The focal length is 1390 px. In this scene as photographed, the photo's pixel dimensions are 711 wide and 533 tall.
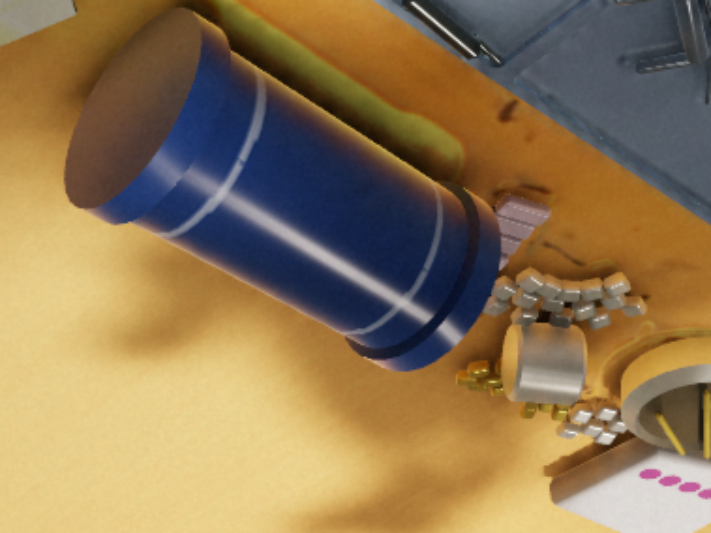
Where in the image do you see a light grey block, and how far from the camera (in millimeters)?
(661, 485), 357 millimeters

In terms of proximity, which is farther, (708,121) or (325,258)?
(708,121)

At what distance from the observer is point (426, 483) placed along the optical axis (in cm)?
37.8

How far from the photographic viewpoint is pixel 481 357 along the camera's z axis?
0.33m

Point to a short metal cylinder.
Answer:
[548, 366]

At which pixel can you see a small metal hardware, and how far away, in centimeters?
(695, 49), 23.9 centimeters

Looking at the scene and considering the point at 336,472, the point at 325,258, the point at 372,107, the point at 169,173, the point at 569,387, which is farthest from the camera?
the point at 336,472

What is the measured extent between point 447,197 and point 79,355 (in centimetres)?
11.3

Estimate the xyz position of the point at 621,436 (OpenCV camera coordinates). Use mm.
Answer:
(69, 44, 358)

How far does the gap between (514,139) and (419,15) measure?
4.4cm

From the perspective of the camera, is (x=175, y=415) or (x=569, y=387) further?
(x=175, y=415)

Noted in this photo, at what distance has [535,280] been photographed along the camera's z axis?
296mm

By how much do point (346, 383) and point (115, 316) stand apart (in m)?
0.06

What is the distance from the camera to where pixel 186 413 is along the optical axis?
0.35 meters

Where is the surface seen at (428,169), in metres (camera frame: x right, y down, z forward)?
(0.014, -0.019, 0.274)

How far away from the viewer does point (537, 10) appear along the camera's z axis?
0.24 meters

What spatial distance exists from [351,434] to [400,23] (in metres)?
0.14

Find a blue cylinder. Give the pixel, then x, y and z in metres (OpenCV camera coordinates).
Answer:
[284,205], at (-0.012, -0.010, 0.231)

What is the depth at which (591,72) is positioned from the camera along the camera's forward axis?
0.25m

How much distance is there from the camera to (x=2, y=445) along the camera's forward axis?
14.24 inches

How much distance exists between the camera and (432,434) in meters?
0.36
